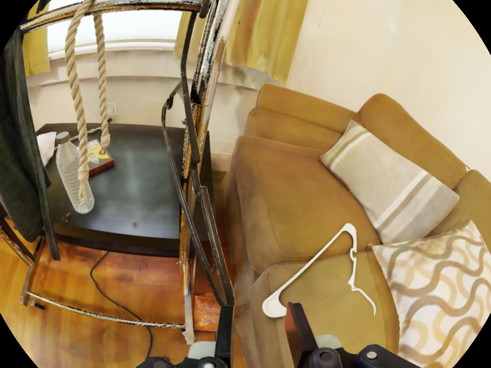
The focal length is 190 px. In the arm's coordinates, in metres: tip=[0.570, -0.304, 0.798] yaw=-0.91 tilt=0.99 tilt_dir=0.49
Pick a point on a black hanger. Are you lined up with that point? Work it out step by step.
Black hanger: at (217, 286)
Spot straight below the gripper: (200, 345)
Gap right in the image ≈ -0.021 m (as if seen from straight overhead; perspective puts the point's pixel right of the landing spot)
Gap up in the image ≈ 0.034 m
Image right, in the arm's axes = (cos(yaw), sin(yaw)) = (cos(-0.91), sin(-0.91)) = (0.614, -0.790)
Image up, in the arm's axes = (-sin(yaw), cos(yaw)) = (0.790, 0.614)
Move = gap right × image right + gap up × image up = -0.021 × (0.614, -0.790) + 0.034 × (0.790, 0.614) = (0.014, 0.037) m
Target = tip + move = (0.570, -0.304) + (0.014, 0.037) = (0.584, -0.267) m
Length of the move = √(0.014² + 0.037²) = 0.040 m
Lined up (within 0.02 m)? 0.040 ≥ 0.02, so no
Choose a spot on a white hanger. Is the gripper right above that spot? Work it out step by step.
White hanger: at (273, 304)
Spot straight below the gripper: (200, 345)
Gap right in the image ≈ 0.111 m
Gap up in the image ≈ 0.078 m
Image right, in the arm's axes = (cos(yaw), sin(yaw)) = (cos(-0.91), sin(-0.91)) = (0.614, -0.790)
Image up, in the arm's axes = (-sin(yaw), cos(yaw)) = (0.790, 0.614)
Move = gap right × image right + gap up × image up = 0.111 × (0.614, -0.790) + 0.078 × (0.790, 0.614) = (0.130, -0.040) m
Target = tip + move = (0.570, -0.304) + (0.130, -0.040) = (0.700, -0.344) m
Length of the move = √(0.130² + (-0.040)²) = 0.136 m
Lined up (within 0.02 m)? 0.136 ≥ 0.02, so no
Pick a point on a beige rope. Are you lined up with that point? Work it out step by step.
Beige rope: at (72, 63)
Spot straight below the gripper: (200, 345)
Gap right in the image ≈ -0.205 m
Gap up in the image ≈ 0.129 m
Image right, in the arm's axes = (cos(yaw), sin(yaw)) = (cos(-0.91), sin(-0.91)) = (0.614, -0.790)
Image up, in the arm's axes = (-sin(yaw), cos(yaw)) = (0.790, 0.614)
Move = gap right × image right + gap up × image up = -0.205 × (0.614, -0.790) + 0.129 × (0.790, 0.614) = (-0.024, 0.241) m
Target = tip + move = (0.570, -0.304) + (-0.024, 0.241) = (0.546, -0.063) m
Length of the move = √((-0.024)² + 0.241²) = 0.242 m
Lined up (within 0.02 m)? 0.242 ≥ 0.02, so no
